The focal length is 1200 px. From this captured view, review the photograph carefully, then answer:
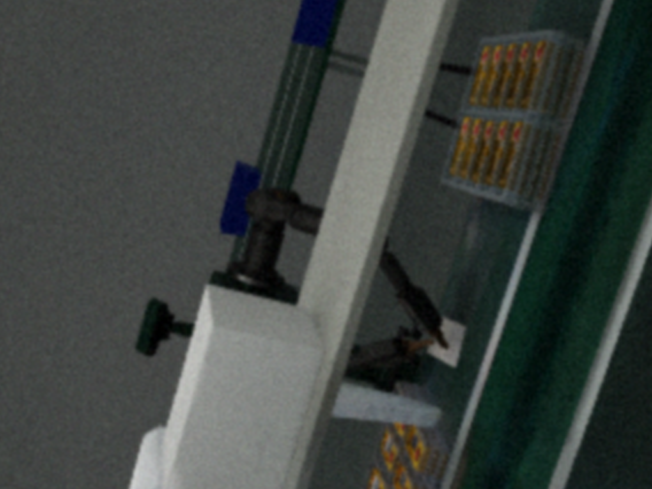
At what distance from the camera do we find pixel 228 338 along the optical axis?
6.615 ft

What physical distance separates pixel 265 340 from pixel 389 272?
2.448 feet

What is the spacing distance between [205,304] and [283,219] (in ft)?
3.286

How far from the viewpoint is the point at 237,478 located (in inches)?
81.96

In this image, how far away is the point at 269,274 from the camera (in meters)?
3.290

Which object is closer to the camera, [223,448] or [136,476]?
[223,448]

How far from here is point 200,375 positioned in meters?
2.026

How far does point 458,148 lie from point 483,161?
0.780 ft

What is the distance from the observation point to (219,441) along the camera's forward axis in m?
2.060

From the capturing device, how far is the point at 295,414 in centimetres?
206.6

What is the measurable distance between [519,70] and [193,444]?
107.6cm

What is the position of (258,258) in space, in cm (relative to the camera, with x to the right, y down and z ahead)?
(-18.4, 3.7, 326.2)

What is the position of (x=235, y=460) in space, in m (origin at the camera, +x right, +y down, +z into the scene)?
(-0.157, 0.373, 2.073)

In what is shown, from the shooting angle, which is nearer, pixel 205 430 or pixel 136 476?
pixel 205 430

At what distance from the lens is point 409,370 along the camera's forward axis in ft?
11.275

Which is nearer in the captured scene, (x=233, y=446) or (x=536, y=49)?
(x=233, y=446)

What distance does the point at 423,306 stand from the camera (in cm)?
268.5
